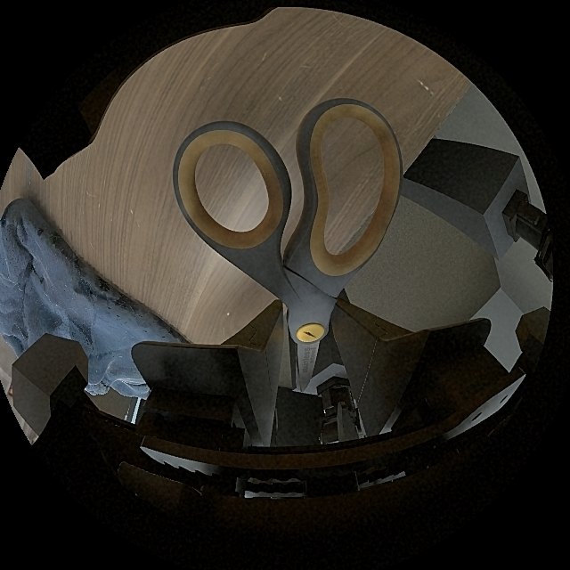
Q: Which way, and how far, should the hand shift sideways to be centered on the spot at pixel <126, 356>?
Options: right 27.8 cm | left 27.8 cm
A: left 27.8 cm
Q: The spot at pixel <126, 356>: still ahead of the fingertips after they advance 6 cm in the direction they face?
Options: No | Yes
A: Yes
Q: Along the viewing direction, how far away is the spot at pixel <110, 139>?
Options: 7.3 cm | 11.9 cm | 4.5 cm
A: 11.9 cm
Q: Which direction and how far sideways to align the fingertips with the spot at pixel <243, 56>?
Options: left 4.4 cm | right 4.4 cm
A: left 4.4 cm
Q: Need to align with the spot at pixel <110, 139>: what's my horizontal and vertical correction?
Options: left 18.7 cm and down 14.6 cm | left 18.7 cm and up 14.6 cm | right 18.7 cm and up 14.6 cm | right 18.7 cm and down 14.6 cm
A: left 18.7 cm and up 14.6 cm
